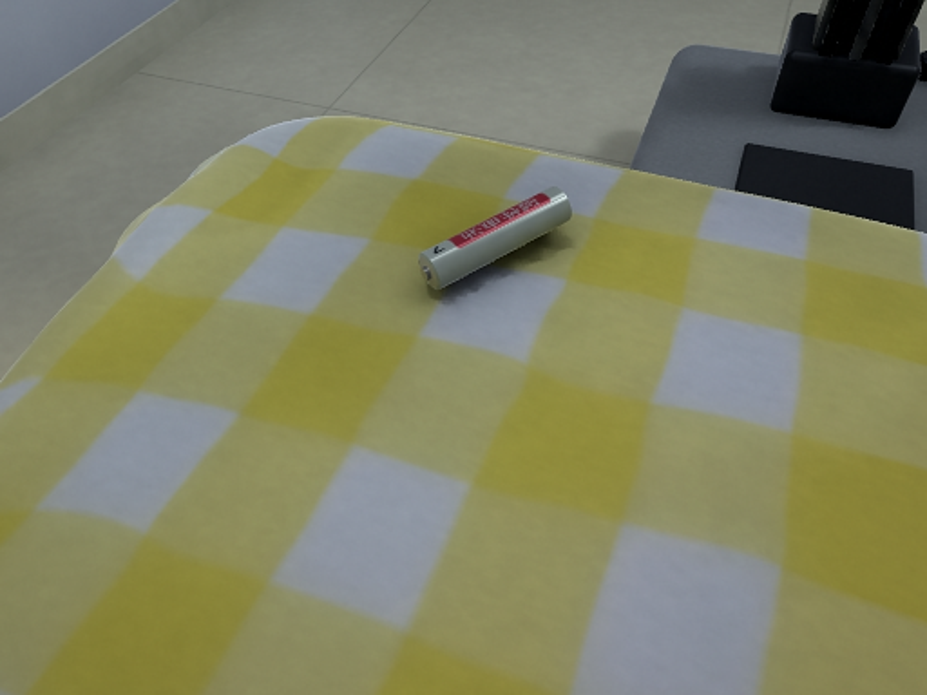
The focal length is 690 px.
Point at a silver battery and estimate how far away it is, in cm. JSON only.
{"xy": [504, 227], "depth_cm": 17.7}
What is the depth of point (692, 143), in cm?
91.6
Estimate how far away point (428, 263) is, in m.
0.17
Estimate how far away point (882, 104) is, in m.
0.89
